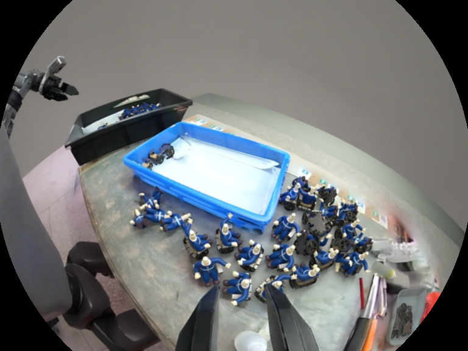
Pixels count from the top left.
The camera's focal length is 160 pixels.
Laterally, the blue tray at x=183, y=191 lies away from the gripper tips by 9 cm left.
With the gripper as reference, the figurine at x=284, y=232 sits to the right.
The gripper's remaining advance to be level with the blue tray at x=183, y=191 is 20 cm.
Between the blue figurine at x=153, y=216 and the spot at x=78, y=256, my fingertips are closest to the blue figurine at x=153, y=216.
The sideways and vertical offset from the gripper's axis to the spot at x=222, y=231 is 2 cm left and 4 cm down.
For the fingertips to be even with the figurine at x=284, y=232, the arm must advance 17 cm.
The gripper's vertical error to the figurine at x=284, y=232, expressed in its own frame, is 6 cm down.
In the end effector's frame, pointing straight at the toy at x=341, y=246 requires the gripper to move down.
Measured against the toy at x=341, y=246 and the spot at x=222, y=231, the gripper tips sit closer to the spot at x=222, y=231.
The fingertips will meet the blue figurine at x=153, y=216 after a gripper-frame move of 16 cm left, 4 cm down and 18 cm forward.
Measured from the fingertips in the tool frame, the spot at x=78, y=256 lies 39 cm left, 16 cm down and 13 cm forward.
